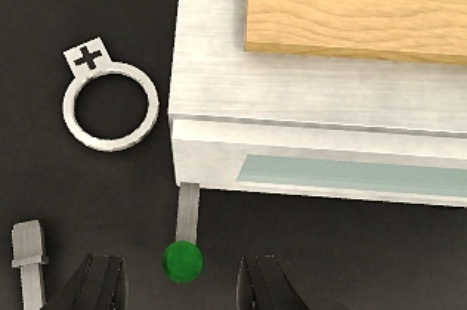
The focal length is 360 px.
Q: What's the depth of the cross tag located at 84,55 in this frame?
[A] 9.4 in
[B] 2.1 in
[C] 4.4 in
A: A
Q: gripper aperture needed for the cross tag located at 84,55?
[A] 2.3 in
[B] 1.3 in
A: A
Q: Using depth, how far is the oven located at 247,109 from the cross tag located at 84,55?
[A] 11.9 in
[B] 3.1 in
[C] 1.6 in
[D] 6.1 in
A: D
